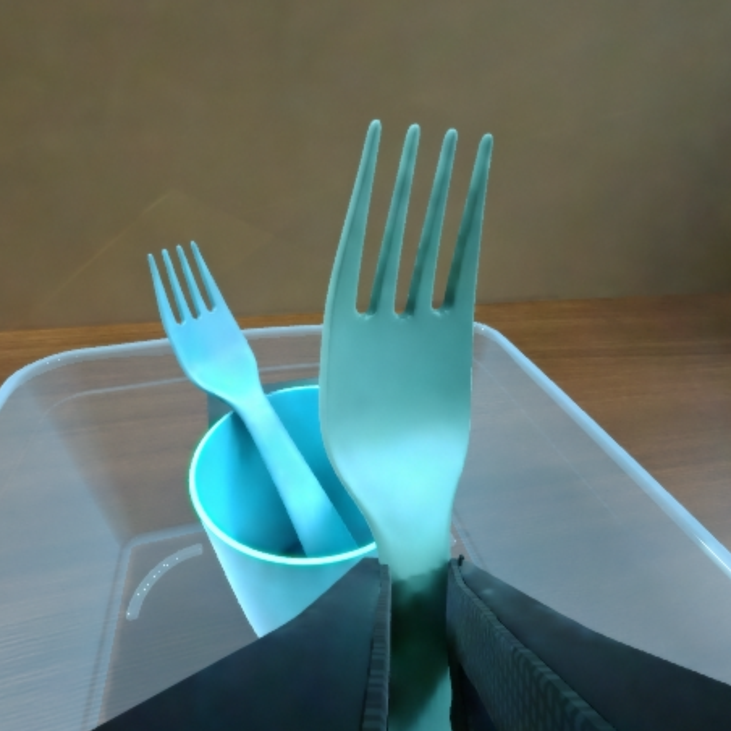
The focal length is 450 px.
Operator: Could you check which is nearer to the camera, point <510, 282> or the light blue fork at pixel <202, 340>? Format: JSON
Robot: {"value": "light blue fork at pixel <202, 340>"}
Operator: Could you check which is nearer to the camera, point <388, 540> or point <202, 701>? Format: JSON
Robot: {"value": "point <202, 701>"}
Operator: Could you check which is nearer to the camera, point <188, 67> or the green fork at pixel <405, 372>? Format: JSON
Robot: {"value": "green fork at pixel <405, 372>"}
